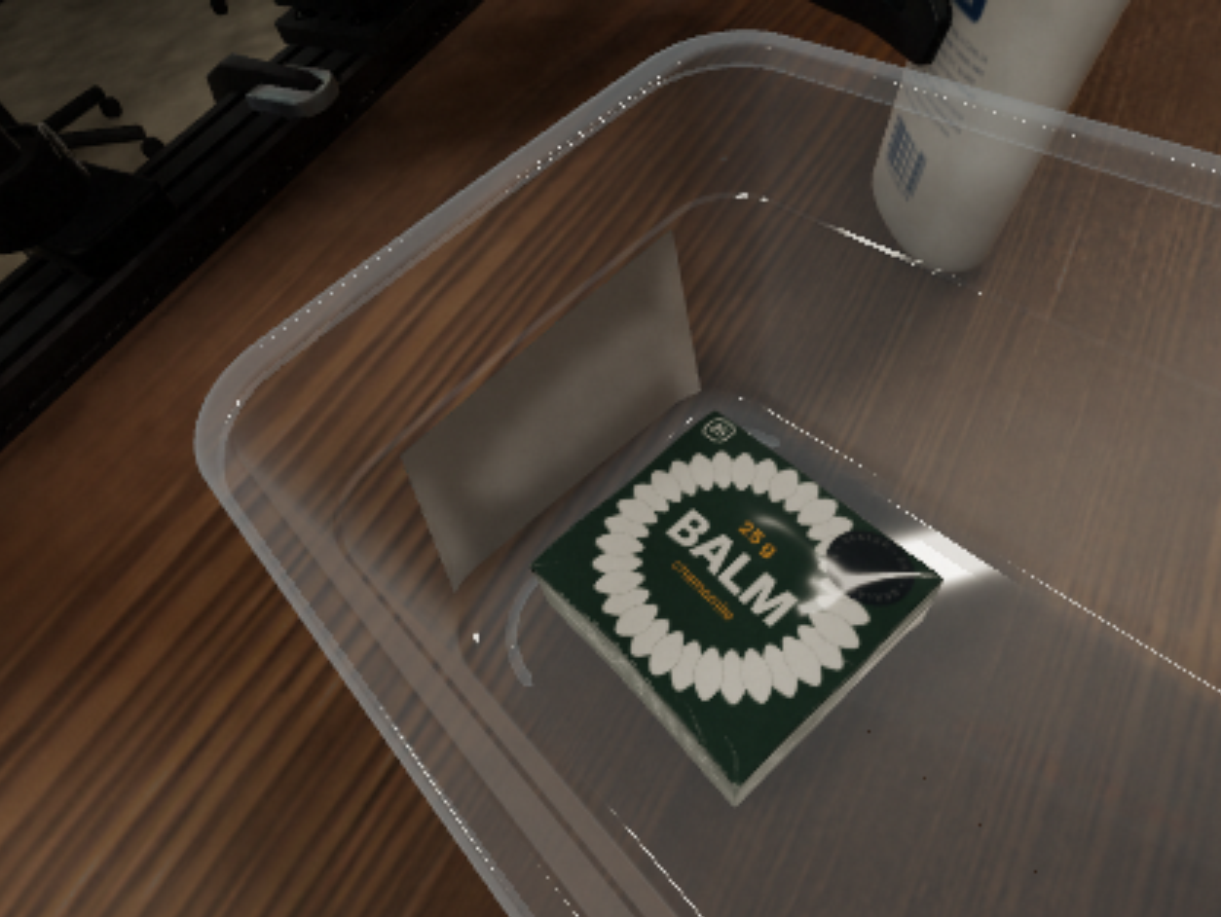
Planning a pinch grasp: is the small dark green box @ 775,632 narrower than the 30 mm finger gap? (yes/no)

No.

